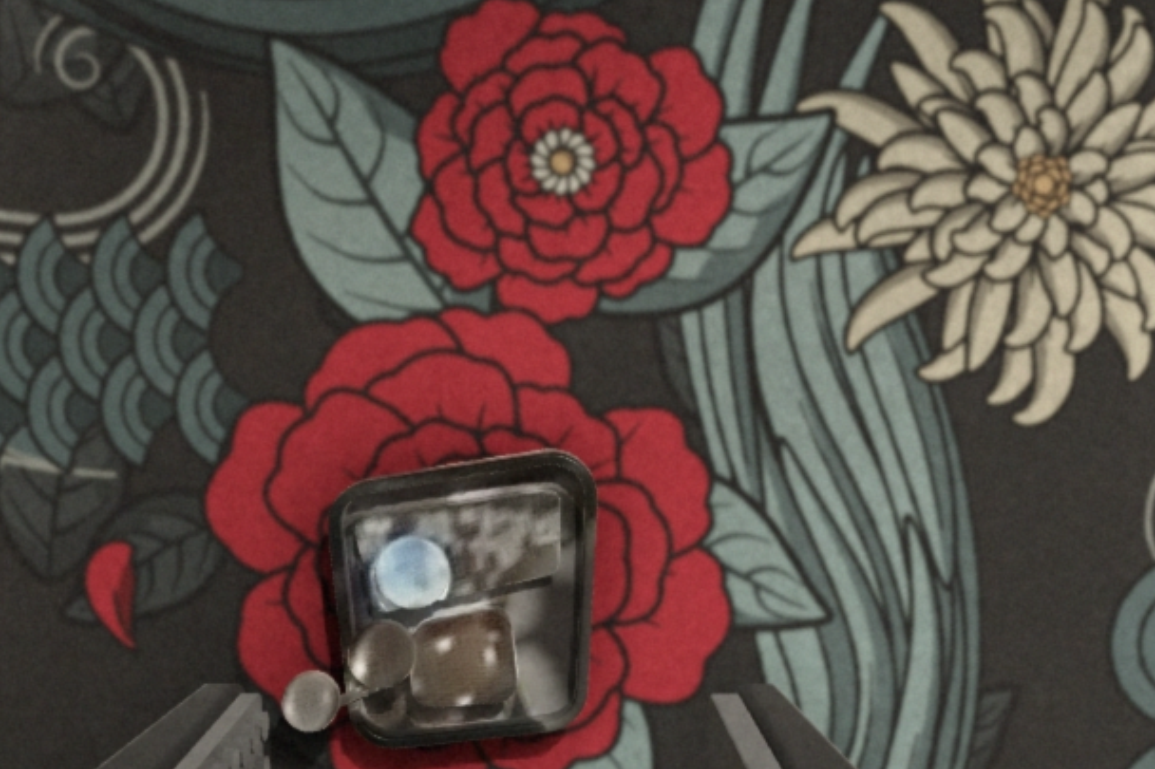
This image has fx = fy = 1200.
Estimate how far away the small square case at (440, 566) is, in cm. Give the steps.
True span ≈ 3.8 cm
Edge pixels: (432, 743), (446, 465)
Apparent span = √((446 − 432)² + (743 − 465)²) = 278 px
Distance = focal length × true span / apparent span = 1200 × 3.8 / 278 = 16.4 cm
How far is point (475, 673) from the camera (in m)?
0.159
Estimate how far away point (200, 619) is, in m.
0.166
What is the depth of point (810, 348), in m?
0.162
